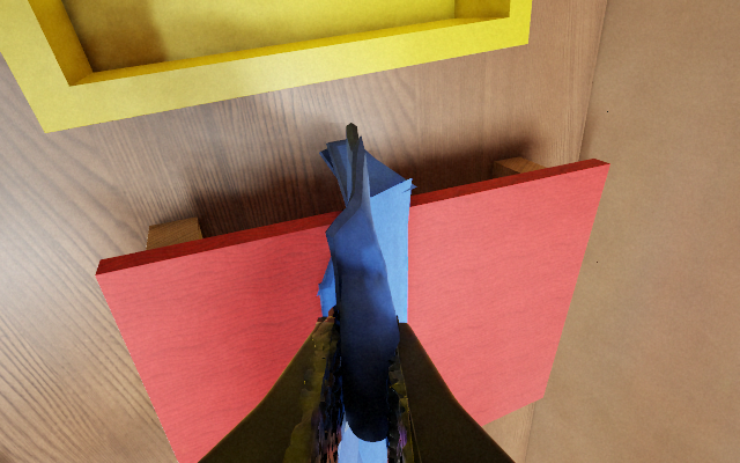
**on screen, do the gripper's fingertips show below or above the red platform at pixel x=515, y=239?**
below

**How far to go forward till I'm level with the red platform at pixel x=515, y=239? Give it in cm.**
26.7

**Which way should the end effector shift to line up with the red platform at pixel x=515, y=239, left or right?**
right

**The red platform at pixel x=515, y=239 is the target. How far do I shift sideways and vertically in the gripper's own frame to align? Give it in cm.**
14.4 to the right, then 12.7 down

